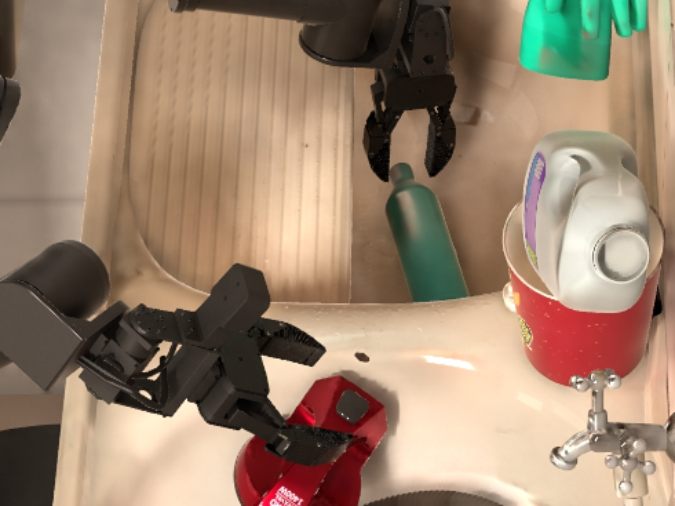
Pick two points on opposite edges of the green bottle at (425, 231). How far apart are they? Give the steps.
Real size ~ 6.3 cm
Opposite edges: (394, 242), (446, 225)
Size in the image = sqrt((446 - 394)**2 + (242 - 225)**2) = 55 px
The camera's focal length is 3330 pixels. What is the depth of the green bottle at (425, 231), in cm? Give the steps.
Distance = focal length * real size / size in the image = 3330 * 6.3 / 55 = 381.4 cm
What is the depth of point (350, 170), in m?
3.708
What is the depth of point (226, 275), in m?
3.066
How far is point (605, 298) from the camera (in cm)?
310.1
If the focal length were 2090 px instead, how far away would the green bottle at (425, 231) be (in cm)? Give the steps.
Distance = focal length * real size / size in the image = 2090 * 6.3 / 55 = 239.4 cm
